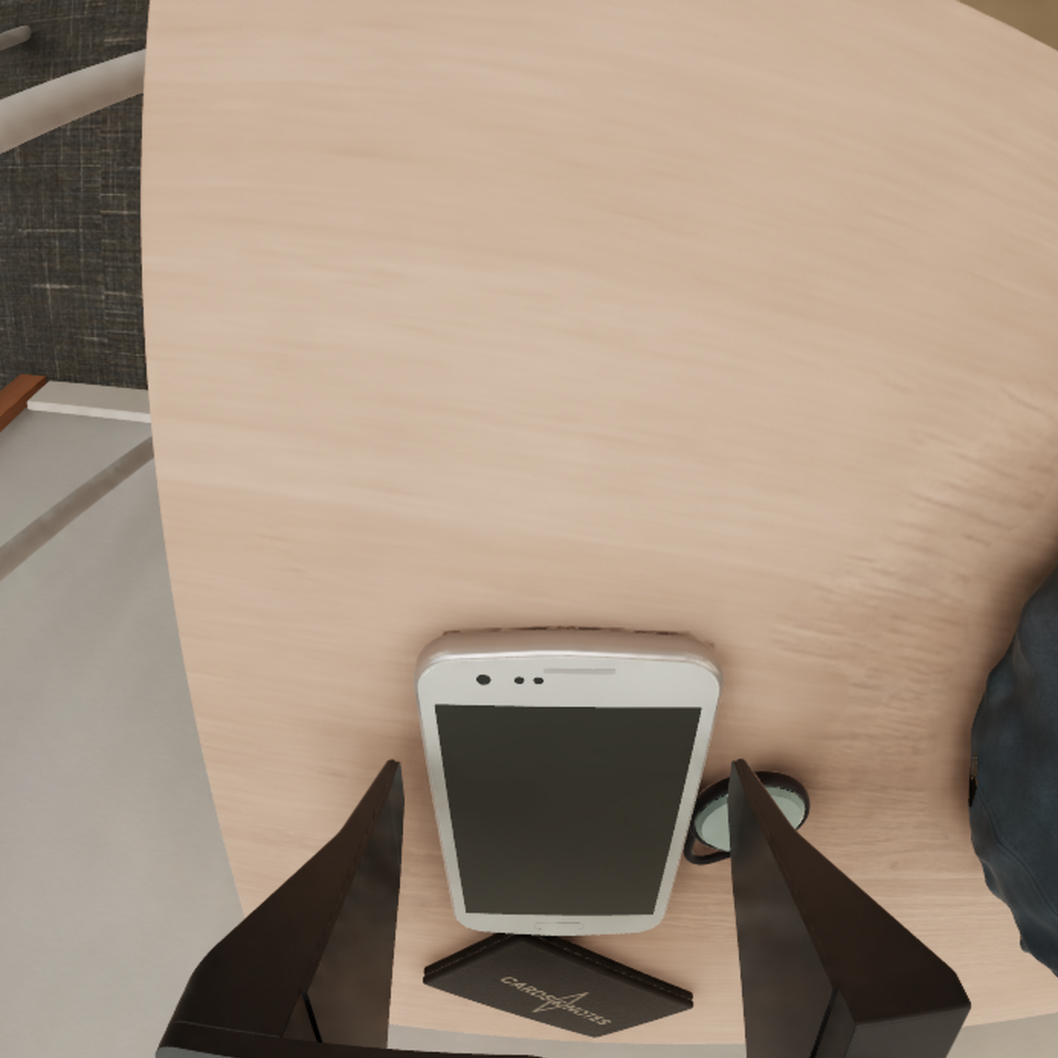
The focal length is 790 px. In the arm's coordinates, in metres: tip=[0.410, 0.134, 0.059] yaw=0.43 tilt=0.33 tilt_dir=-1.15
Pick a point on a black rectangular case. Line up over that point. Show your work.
Black rectangular case: pixel (544, 991)
Spot straight below the gripper: (566, 756)
Offset right in the image ≈ -0.007 m
Offset up in the image ≈ -0.150 m
Image right, in the arm's axes = (cos(yaw), sin(yaw)) = (cos(0.43), sin(0.43)) = (0.909, 0.417)
Image up, in the arm's axes = (-sin(yaw), cos(yaw)) = (-0.417, 0.909)
Move = offset right × image right + offset up × image up = -0.007 × (0.909, 0.417) + (-0.150) × (-0.417, 0.909) = (0.056, -0.139) m
New position = tip + move = (0.410, 0.134) + (0.056, -0.139) = (0.466, -0.005) m
Length of the move = √(0.056² + (-0.139)²) = 0.150 m
Lined up before the move (within 0.02 m)? 0.150 ≥ 0.02, so no
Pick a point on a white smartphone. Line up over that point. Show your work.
White smartphone: pixel (561, 806)
Spot straight below the gripper: (566, 756)
Offset right in the image ≈ -0.002 m
Offset up in the image ≈ -0.020 m
Image right, in the arm's axes = (cos(yaw), sin(yaw)) = (cos(0.43), sin(0.43)) = (0.909, 0.417)
Image up, in the arm's axes = (-sin(yaw), cos(yaw)) = (-0.417, 0.909)
Move = offset right × image right + offset up × image up = -0.002 × (0.909, 0.417) + (-0.020) × (-0.417, 0.909) = (0.007, -0.019) m
New position = tip + move = (0.410, 0.134) + (0.007, -0.019) = (0.417, 0.115) m
Length of the move = √(0.007² + (-0.019)²) = 0.02025 m
Lined up before the move (within 0.02 m)? 0.02025 ≥ 0.02, so no
